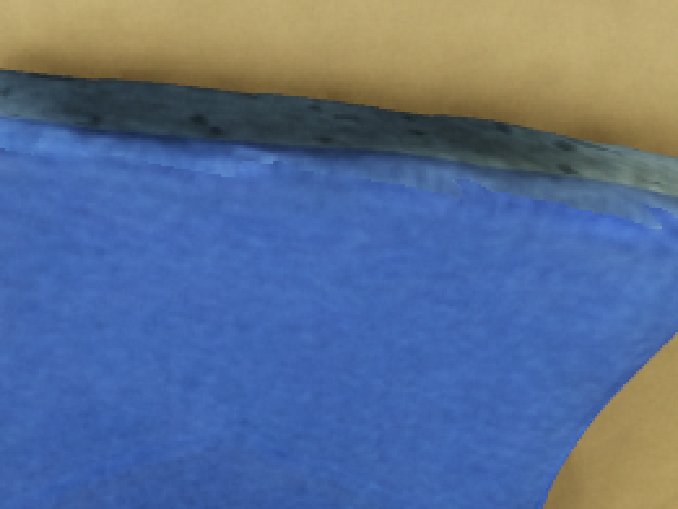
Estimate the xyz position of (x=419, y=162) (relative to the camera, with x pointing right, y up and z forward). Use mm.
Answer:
(6, 7, 64)

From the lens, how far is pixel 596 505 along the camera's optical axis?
11.3 cm

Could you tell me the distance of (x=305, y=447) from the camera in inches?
3.22

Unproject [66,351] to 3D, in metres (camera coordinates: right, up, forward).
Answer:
(-0.025, -0.009, 0.074)

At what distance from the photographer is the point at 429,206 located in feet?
0.207

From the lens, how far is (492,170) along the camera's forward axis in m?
0.066

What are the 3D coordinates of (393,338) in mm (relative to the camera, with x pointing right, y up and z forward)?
(5, -7, 74)

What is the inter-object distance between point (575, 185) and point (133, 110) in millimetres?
34

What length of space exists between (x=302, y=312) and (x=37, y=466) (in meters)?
0.033

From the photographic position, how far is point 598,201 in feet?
0.219

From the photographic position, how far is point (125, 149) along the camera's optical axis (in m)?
0.061

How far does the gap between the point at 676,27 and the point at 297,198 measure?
0.039 metres

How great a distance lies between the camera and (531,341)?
2.95 inches

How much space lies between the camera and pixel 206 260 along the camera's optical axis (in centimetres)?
6.8

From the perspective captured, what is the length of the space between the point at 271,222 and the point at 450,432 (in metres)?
0.031

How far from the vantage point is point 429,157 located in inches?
2.57
